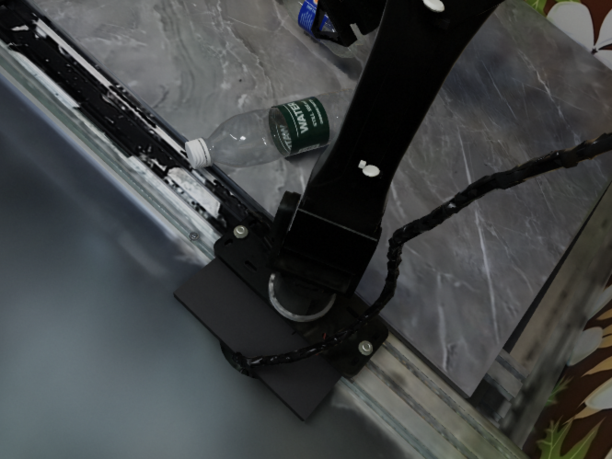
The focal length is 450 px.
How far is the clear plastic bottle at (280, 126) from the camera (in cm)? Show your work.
Real span ≈ 6.0 cm
Edges: (275, 105), (288, 156)
Span in pixels = √((288 − 275)² + (156 − 105)²) = 53 px
Distance from the camera = focal length × real span / span in pixels = 450 × 6.0 / 53 = 50.9 cm
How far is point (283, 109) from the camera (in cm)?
51.8
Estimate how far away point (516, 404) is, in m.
0.554
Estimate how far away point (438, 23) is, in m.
0.227
